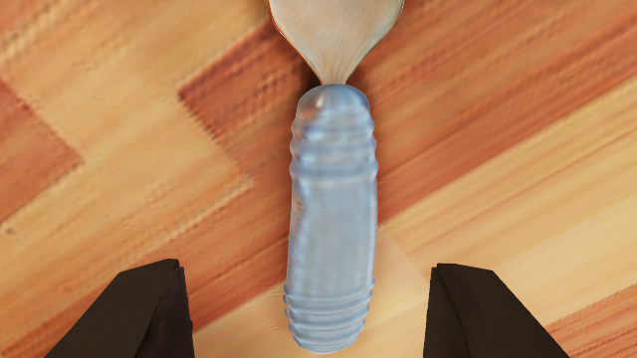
Question: Checking: how far is the spoon near (343,216) from my camera right now?
Answer: About 0.116m.

Question: I want to know how far point (629,183) is from the camera.
Answer: That's 0.131m.

Question: Is point (606,268) at less than 0.3m from the camera? Yes or no?
Answer: Yes.

Question: Tell me how far into the scene point (309,316) sits, measured from the camera.
Answer: 0.135m, roughly.

Question: depth of point (273,183)
Answer: Estimated at 0.132m.

